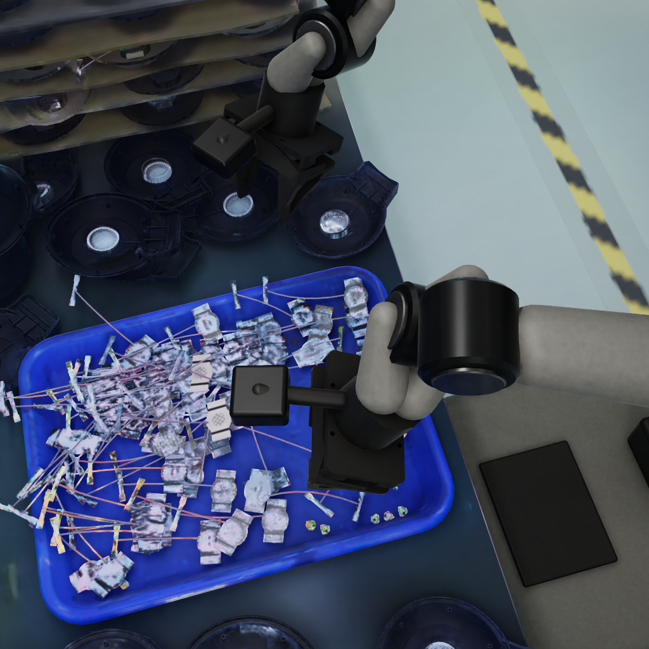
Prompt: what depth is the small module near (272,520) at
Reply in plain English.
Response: The camera is separated from the small module near (272,520) by 790 millimetres.

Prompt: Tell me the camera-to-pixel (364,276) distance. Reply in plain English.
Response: Measured from the camera, pixel (364,276) is 884 millimetres away.

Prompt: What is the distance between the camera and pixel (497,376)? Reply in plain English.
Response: Measured from the camera, pixel (497,376) is 526 millimetres away.

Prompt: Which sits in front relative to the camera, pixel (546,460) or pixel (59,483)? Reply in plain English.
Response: Of pixel (59,483) and pixel (546,460), the one nearer the lens is pixel (59,483).

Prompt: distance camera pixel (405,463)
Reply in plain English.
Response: Pixel (405,463) has a depth from the camera of 819 millimetres.

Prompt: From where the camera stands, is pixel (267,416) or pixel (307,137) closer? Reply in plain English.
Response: Between pixel (307,137) and pixel (267,416), the nearer to the camera turns out to be pixel (267,416).

